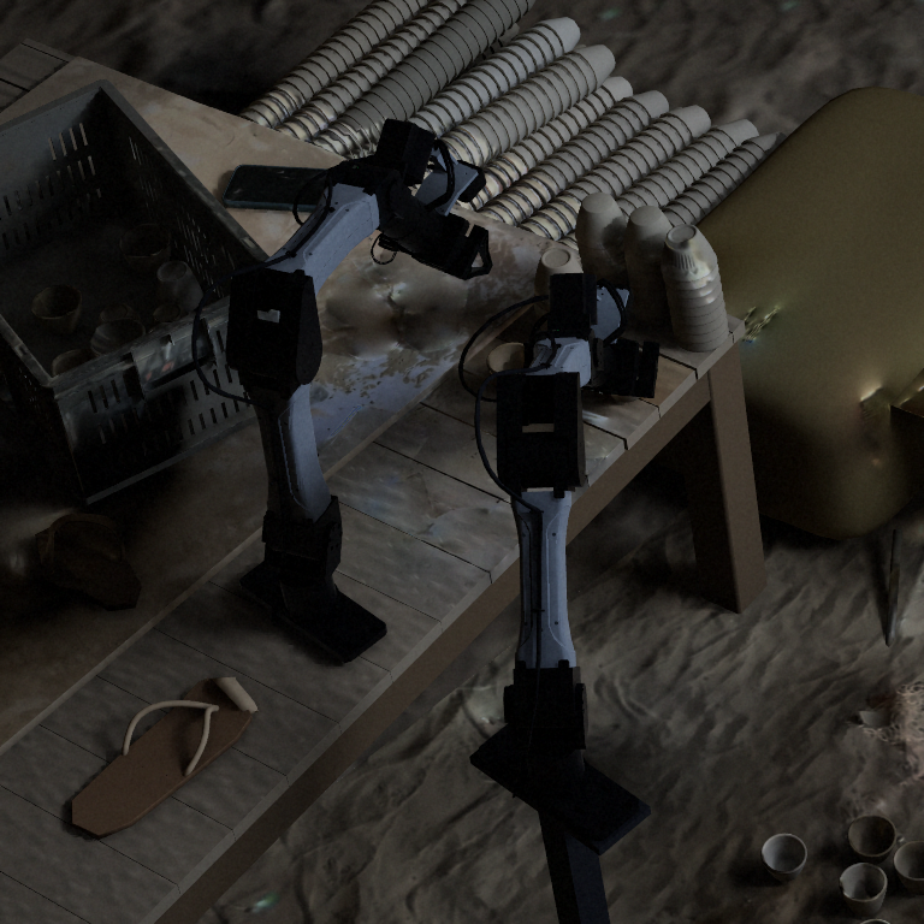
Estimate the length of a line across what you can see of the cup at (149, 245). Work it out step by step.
True span ≈ 7.0 cm
Edges: (130, 265), (167, 228)
Span in the image = √((167 - 130)² + (265 - 228)²) = 52 px
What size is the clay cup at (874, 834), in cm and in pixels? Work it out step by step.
True span ≈ 6.4 cm
Edges: (855, 854), (890, 819)
Span in the image = √((890 - 855)² + (854 - 819)²) = 49 px
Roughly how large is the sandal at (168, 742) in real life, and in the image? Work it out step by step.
True span ≈ 25.6 cm
Edges: (72, 819), (240, 685)
Span in the image = √((240 - 72)² + (819 - 685)²) = 215 px
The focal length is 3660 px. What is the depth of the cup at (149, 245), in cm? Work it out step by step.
Depth = focal length · true span / span in the image = 3660 · 7.0 / 52 = 492.7 cm
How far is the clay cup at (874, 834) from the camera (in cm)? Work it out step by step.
Depth = focal length · true span / span in the image = 3660 · 6.4 / 49 = 478.0 cm
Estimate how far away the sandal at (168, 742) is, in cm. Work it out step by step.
Depth = focal length · true span / span in the image = 3660 · 25.6 / 215 = 435.8 cm
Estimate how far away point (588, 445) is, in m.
4.483
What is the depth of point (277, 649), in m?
4.307
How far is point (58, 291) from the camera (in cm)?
475.7
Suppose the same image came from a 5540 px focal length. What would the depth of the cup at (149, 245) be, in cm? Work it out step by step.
Depth = focal length · true span / span in the image = 5540 · 7.0 / 52 = 745.8 cm
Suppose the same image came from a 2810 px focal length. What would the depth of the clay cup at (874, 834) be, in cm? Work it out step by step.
Depth = focal length · true span / span in the image = 2810 · 6.4 / 49 = 367.0 cm
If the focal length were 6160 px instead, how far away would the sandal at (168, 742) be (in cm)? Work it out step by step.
Depth = focal length · true span / span in the image = 6160 · 25.6 / 215 = 733.5 cm
